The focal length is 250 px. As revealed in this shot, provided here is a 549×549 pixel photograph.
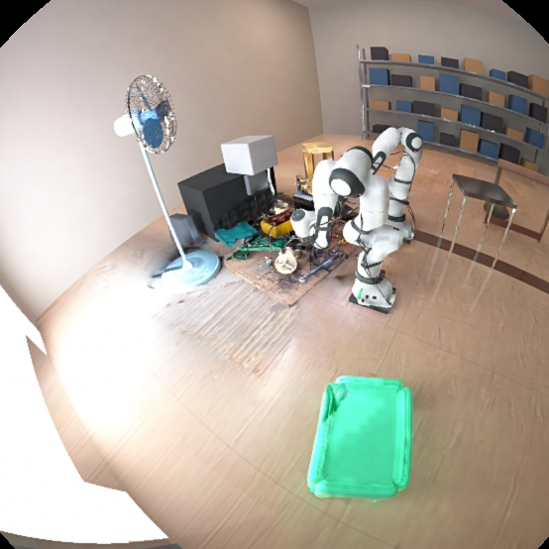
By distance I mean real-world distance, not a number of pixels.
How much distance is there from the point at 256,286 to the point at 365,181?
0.831 m

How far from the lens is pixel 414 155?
1.196m

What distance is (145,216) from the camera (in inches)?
90.23

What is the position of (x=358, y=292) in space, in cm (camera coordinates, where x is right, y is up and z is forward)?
(39.9, -8.5, 116.0)

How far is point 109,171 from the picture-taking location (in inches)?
71.61

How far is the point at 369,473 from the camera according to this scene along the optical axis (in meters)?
0.468

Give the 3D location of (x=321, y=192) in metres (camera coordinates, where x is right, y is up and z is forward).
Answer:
(0.173, 0.304, 0.895)

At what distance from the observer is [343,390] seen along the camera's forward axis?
2.199ft

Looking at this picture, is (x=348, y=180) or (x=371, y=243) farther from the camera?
(x=371, y=243)

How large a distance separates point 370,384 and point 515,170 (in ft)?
6.665

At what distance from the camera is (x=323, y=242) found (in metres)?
1.087

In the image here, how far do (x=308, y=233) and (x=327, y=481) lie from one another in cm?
101.6

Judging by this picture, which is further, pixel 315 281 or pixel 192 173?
pixel 192 173

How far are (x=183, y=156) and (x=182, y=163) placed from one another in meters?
0.080

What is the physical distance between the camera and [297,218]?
1109 millimetres

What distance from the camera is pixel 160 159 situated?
222.3 centimetres

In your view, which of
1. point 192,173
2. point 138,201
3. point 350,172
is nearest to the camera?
point 350,172
